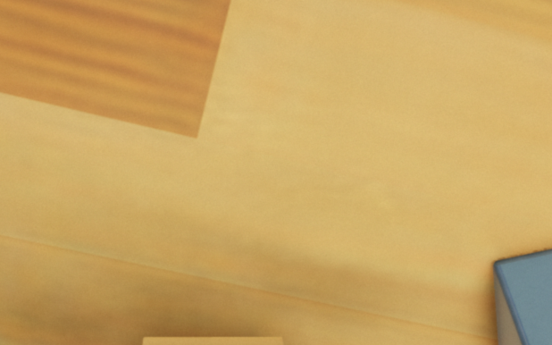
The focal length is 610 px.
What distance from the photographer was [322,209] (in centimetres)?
12.0

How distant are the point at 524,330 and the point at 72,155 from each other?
9.2 centimetres

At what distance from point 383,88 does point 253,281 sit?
46 millimetres

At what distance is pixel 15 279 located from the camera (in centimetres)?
11.9

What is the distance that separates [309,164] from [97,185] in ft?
0.132

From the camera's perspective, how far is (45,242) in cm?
11.7

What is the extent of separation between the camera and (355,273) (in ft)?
0.414

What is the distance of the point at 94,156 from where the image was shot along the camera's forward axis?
11.2 centimetres

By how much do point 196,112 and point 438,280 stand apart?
0.199 ft

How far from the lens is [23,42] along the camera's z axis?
10.3 cm

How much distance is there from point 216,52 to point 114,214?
0.037 meters

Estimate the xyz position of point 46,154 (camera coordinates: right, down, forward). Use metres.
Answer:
(-0.042, -0.004, 0.111)

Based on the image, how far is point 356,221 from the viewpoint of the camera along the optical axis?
0.122m

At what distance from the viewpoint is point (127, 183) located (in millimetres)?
114

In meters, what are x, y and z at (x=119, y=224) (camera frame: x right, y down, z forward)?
(-0.031, 0.010, 0.117)

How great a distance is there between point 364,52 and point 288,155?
0.022 metres

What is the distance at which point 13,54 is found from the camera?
0.341 ft

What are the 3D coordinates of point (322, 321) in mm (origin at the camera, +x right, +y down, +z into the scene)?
(10, 32, 130)
